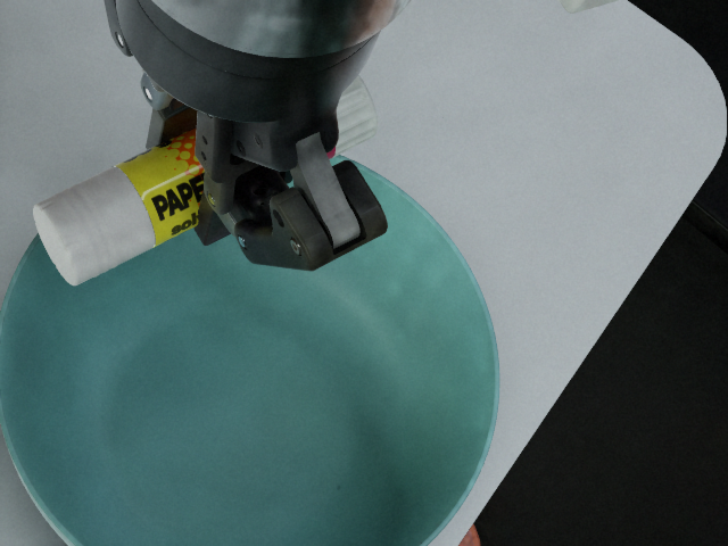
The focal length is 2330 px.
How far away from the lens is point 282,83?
617mm

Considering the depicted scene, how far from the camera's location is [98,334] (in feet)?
2.769

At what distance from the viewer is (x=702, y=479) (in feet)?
5.058

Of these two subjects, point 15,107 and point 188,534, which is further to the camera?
point 15,107

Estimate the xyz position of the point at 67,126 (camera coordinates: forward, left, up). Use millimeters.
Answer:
(882, 112, 55)

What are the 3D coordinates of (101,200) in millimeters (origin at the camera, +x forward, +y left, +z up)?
(737, 83, 23)

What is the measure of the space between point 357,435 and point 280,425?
2.8cm

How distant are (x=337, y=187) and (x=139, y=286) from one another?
0.200 m

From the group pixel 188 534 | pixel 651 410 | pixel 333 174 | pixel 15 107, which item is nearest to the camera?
pixel 333 174

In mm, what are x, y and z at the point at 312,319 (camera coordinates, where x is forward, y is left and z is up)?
(863, 19, -17)

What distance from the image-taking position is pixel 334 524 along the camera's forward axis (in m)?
0.834

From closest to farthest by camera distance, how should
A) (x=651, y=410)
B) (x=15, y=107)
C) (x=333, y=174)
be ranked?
(x=333, y=174), (x=15, y=107), (x=651, y=410)

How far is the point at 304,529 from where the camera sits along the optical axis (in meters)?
0.834

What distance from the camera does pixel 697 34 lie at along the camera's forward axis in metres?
1.665

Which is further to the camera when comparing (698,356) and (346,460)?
(698,356)

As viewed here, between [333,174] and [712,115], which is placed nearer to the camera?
[333,174]

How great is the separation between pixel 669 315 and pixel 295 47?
1.027 m

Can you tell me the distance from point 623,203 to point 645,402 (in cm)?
66.6

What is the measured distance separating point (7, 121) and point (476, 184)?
0.180 metres

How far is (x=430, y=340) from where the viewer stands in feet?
2.761

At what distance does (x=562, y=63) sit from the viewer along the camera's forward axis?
92.3 centimetres

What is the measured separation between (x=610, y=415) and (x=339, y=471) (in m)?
0.725

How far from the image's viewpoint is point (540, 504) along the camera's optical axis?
1.519 metres
